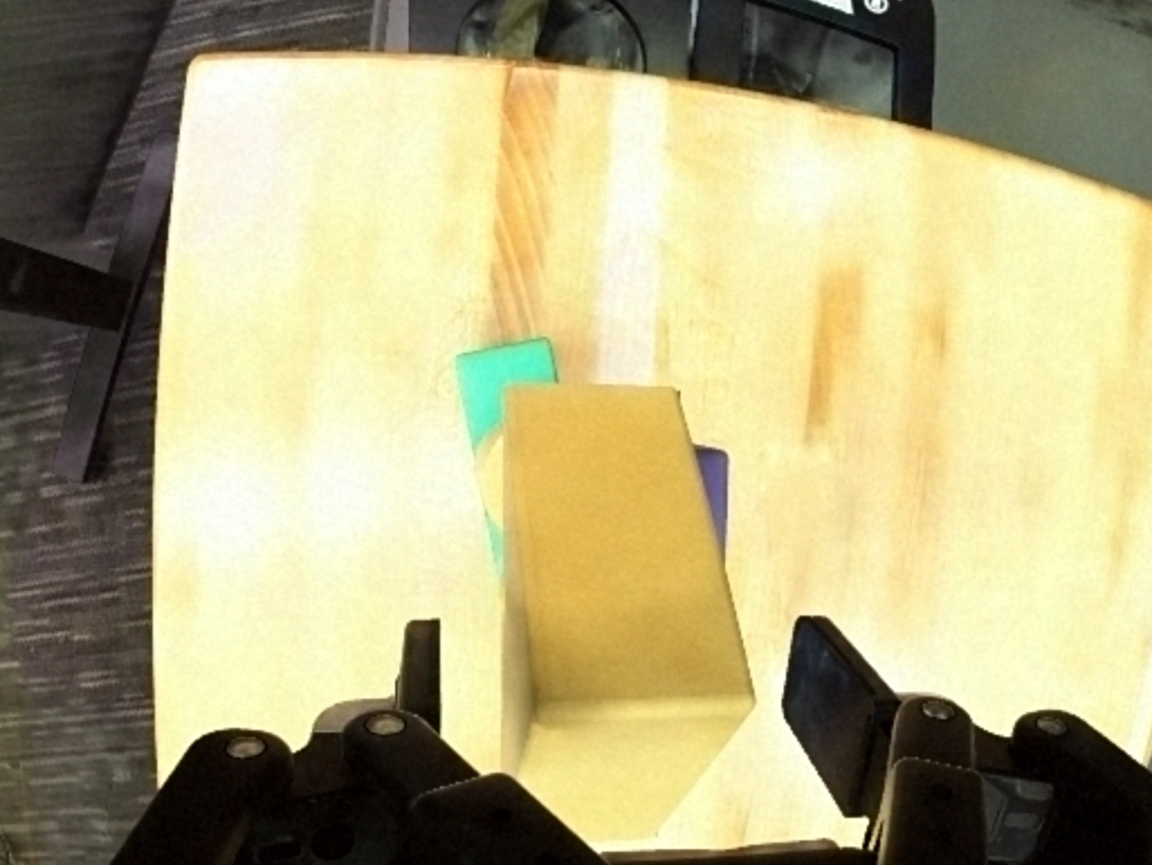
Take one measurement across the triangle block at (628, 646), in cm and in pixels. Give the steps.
True span: about 9.9 cm
Opposite edges: (628, 384), (628, 839)
Span in pixels = 839 - 384 = 455 px
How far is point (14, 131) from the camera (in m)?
1.24
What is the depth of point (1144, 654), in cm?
42.7
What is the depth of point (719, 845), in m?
0.44
